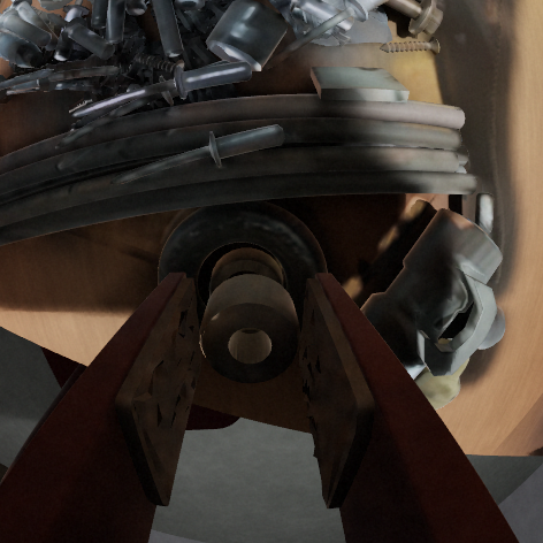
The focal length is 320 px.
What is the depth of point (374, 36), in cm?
6.7
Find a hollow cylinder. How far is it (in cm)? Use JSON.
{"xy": [259, 311], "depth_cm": 6.3}
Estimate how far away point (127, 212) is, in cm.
7.8
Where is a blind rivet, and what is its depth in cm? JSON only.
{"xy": [270, 134], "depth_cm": 6.6}
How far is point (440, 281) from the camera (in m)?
0.075
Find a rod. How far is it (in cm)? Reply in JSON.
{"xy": [421, 160], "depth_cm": 7.2}
